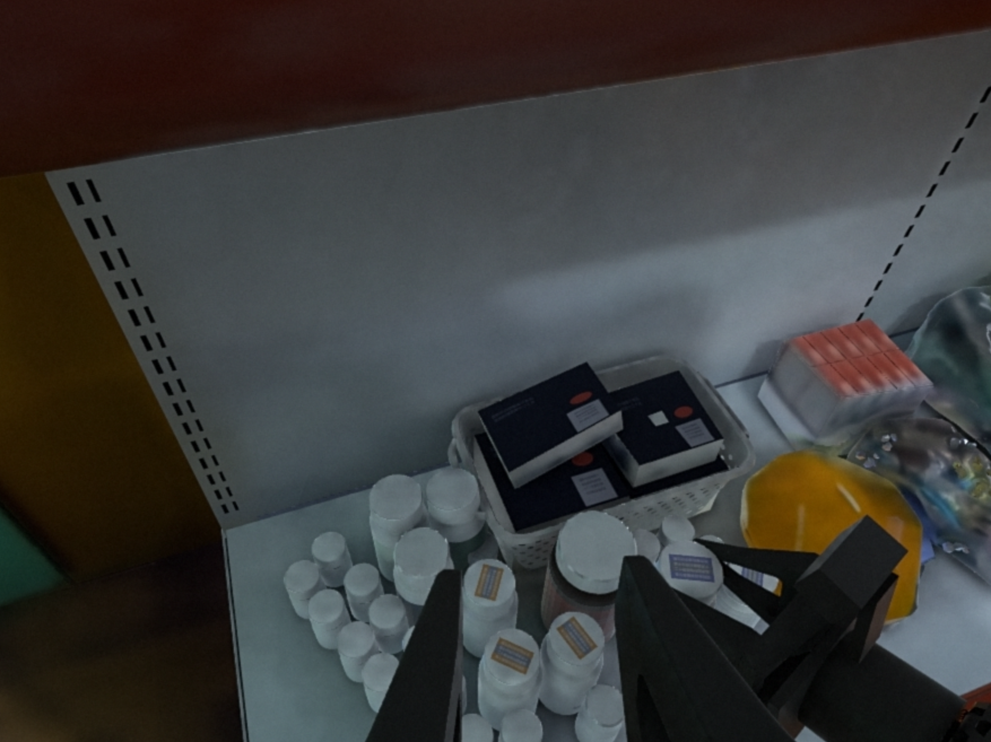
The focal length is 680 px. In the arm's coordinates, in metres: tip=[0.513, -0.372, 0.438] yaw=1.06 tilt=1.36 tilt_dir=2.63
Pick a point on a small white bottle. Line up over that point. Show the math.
Small white bottle: pixel (524, 724)
Spot straight below the gripper: below the image
Offset right in the image ≈ 0.025 m
Offset up in the image ≈ 0.097 m
Image right, in the arm's axes = (cos(yaw), sin(yaw)) = (cos(1.06), sin(1.06)) = (0.489, 0.872)
Image up, in the arm's axes = (-sin(yaw), cos(yaw)) = (-0.872, 0.489)
Move = offset right × image right + offset up × image up = 0.025 × (0.489, 0.872) + 0.097 × (-0.872, 0.489) = (-0.072, 0.069) m
Goal = tip + move = (0.513, -0.372) + (-0.072, 0.069) = (0.441, -0.303) m
Distance to move = √((-0.072)² + 0.069²) = 0.100 m
Lined up to begin with (within 0.02 m)? 0.100 ≥ 0.02, so no
